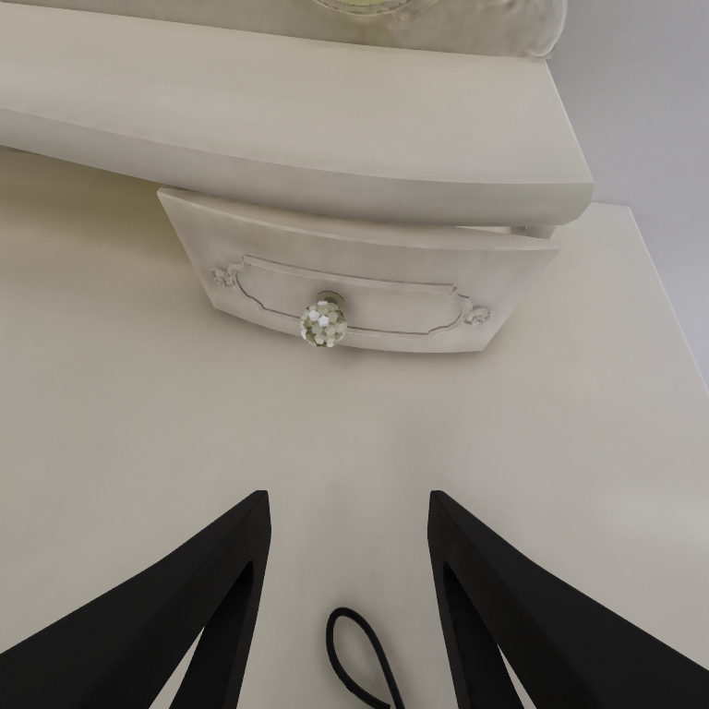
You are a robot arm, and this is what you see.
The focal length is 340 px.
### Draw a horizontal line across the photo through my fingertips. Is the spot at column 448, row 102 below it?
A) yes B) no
B

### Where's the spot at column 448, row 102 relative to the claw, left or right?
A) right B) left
A

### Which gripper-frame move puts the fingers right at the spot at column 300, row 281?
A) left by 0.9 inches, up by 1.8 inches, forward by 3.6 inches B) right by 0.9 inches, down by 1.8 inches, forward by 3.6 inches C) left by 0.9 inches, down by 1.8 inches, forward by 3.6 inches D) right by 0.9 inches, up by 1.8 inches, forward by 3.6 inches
A

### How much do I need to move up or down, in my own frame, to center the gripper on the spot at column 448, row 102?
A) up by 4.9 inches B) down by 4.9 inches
A

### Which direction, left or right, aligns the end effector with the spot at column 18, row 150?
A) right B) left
B

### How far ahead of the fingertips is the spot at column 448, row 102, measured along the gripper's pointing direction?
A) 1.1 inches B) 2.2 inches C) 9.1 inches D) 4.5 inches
D

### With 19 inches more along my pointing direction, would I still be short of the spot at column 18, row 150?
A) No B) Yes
A

